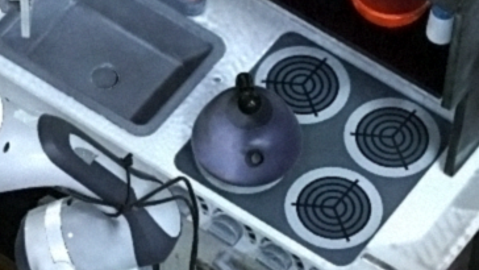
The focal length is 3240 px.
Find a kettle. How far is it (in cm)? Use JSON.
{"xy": [229, 166], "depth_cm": 385.0}
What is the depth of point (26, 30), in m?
3.747
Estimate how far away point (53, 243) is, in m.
3.509
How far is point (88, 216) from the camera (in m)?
3.500
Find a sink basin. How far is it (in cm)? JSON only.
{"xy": [130, 53], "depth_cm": 409.3}
